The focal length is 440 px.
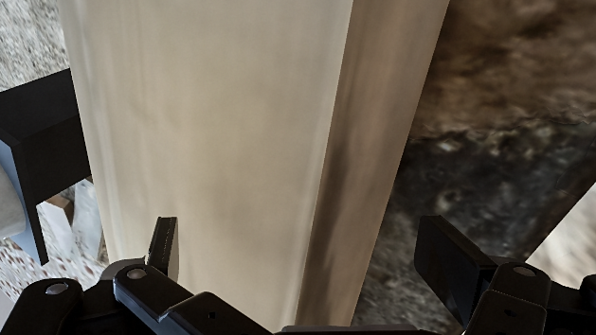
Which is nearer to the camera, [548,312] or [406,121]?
[548,312]

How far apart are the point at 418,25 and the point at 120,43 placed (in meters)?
0.111

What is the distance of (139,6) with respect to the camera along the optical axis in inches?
5.86

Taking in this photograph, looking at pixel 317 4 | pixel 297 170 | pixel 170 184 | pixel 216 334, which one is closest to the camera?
pixel 216 334

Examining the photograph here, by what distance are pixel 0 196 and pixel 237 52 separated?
45.3 centimetres

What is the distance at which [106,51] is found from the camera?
17.7 centimetres

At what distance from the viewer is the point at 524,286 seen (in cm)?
11.5

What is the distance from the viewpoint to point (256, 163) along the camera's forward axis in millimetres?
140

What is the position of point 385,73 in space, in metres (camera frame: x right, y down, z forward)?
(0.023, -0.026, 0.126)

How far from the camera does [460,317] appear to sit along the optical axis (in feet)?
0.456

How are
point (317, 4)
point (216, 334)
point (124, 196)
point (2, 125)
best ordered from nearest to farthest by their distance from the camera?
point (216, 334) < point (317, 4) < point (124, 196) < point (2, 125)

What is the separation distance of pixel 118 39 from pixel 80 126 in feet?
1.487

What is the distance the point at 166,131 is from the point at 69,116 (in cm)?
44.8

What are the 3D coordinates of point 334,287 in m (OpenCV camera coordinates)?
(0.013, 0.048, 0.178)

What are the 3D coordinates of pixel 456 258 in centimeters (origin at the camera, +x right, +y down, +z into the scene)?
(4.7, 2.8, 14.1)

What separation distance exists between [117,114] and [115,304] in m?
0.116

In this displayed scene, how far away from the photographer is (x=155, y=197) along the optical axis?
19.9 cm

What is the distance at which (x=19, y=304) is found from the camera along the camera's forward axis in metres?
0.088

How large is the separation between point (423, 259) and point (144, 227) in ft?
0.455

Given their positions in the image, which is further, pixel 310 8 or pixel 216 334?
pixel 310 8

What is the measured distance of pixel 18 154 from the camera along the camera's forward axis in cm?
42.3

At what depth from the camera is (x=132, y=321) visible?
10.0cm

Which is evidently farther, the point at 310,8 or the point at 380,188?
the point at 380,188
